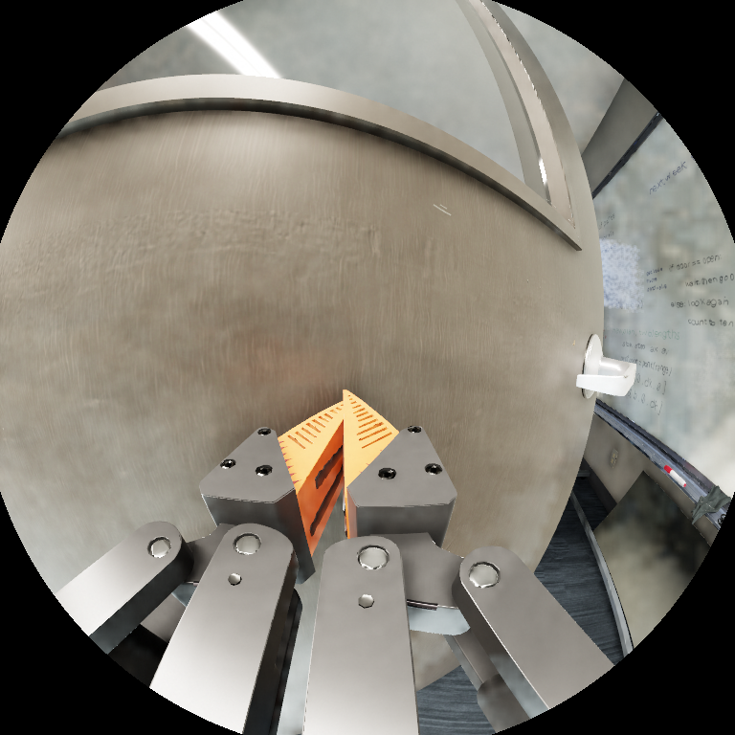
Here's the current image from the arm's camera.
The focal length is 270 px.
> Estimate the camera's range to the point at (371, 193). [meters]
~0.104 meters
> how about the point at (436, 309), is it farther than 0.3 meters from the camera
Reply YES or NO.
NO
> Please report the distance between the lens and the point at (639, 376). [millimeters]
~711 millimeters
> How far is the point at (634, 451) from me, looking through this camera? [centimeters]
~92.1 centimeters
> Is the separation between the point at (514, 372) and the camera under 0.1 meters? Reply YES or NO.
NO
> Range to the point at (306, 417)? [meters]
~0.107 meters
